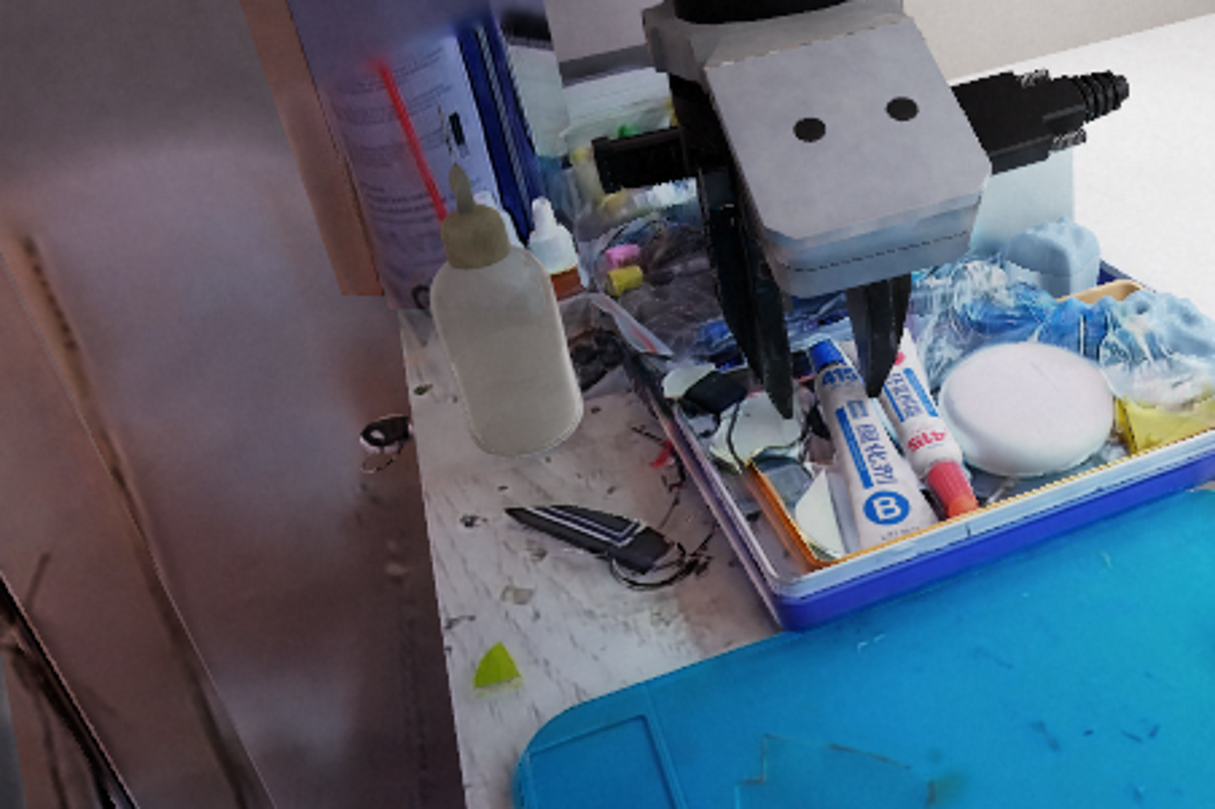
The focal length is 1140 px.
| the translucent squeeze bottle @ [530, 358] width across | 38 mm |
| length estimate for the translucent squeeze bottle @ [530, 358] | 64 mm |
| closest between the white glue tube @ [891, 493] and the translucent squeeze bottle @ [530, 358] | the white glue tube |
